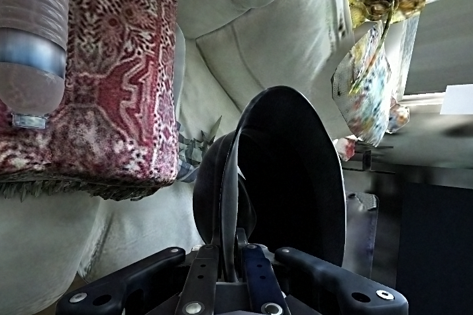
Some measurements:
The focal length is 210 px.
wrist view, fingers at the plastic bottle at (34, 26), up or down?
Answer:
up
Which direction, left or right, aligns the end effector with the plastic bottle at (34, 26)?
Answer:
left
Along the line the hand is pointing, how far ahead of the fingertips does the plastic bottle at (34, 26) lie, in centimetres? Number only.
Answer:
5.6
